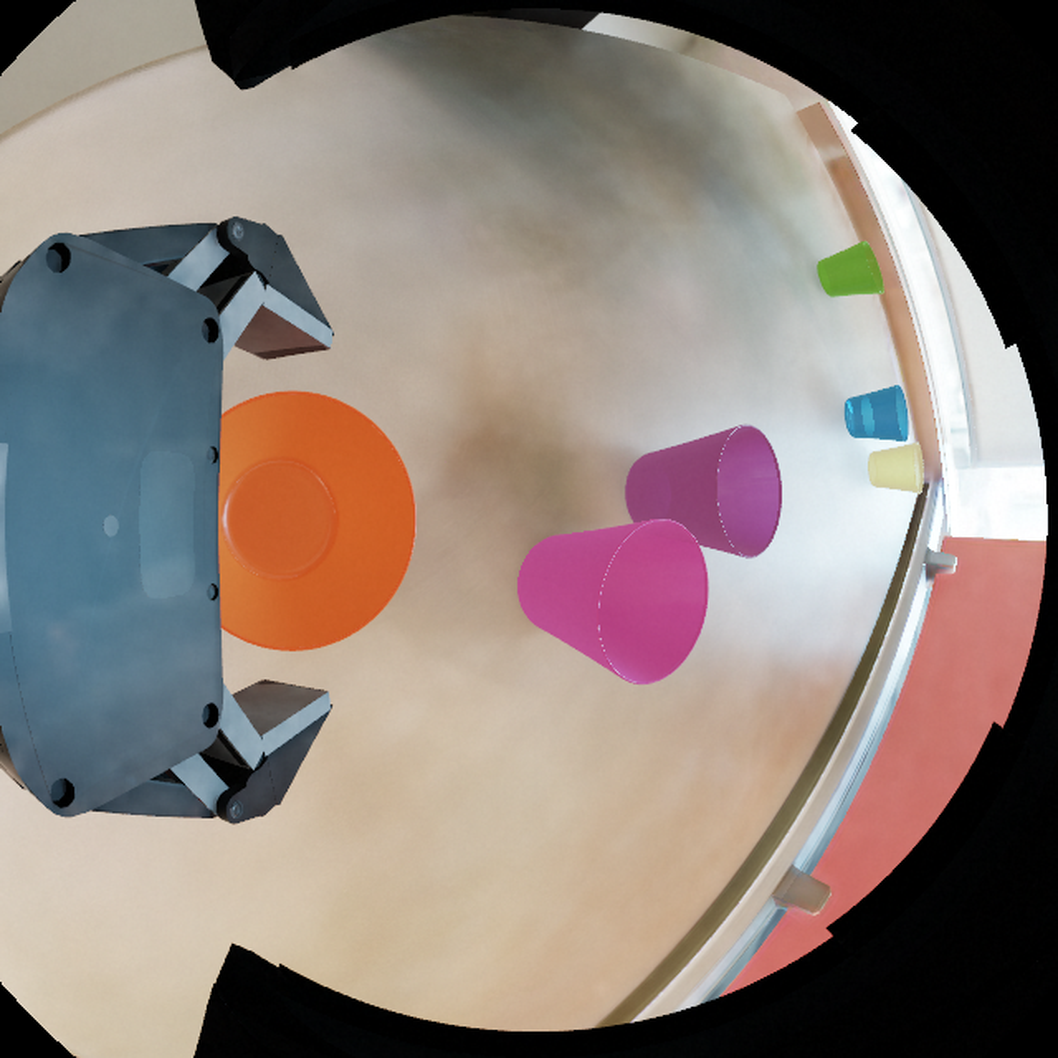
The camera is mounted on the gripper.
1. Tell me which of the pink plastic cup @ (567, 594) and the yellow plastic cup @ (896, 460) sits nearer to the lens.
pink plastic cup
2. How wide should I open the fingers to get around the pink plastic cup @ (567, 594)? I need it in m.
0.097
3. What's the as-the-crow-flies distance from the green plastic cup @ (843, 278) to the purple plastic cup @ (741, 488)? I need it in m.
0.468
